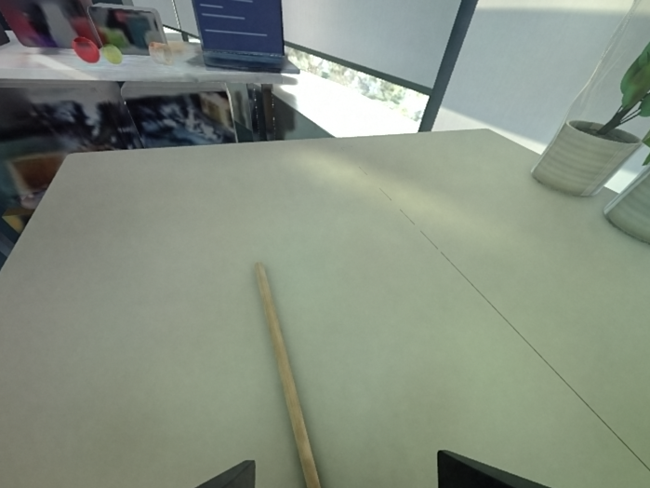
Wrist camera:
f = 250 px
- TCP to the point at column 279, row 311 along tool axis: 140 millimetres
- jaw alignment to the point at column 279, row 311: left by 45 millimetres and up by 33 millimetres
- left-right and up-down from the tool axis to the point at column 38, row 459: left by 160 millimetres and down by 39 millimetres
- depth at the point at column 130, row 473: 135 millimetres
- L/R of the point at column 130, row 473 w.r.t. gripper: left
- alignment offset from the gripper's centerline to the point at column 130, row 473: left by 110 millimetres and down by 46 millimetres
